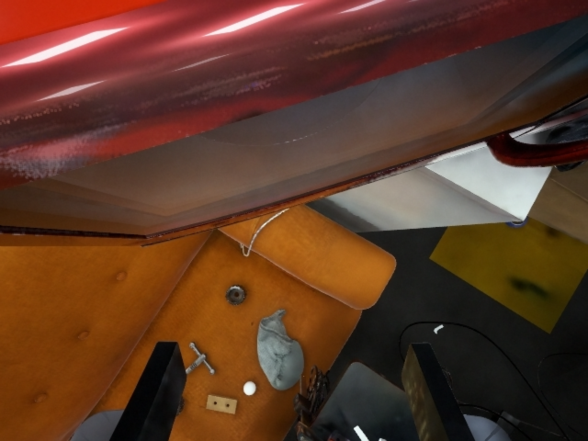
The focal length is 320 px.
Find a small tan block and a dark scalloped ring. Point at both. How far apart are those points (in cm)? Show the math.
Small tan block: at (221, 401), depth ~ 93.4 cm
Dark scalloped ring: at (243, 294), depth ~ 93.4 cm
Offset across the image ~ 32.2 cm
Depth offset = 93.4 - 93.4 = 0.0 cm
Distance = sqrt(offset across the image**2 + depth offset**2) = sqrt(32.2**2 + 0.0**2) = 32.2 cm
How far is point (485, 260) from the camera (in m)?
1.388
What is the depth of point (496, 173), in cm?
34.3
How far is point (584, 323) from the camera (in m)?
1.369
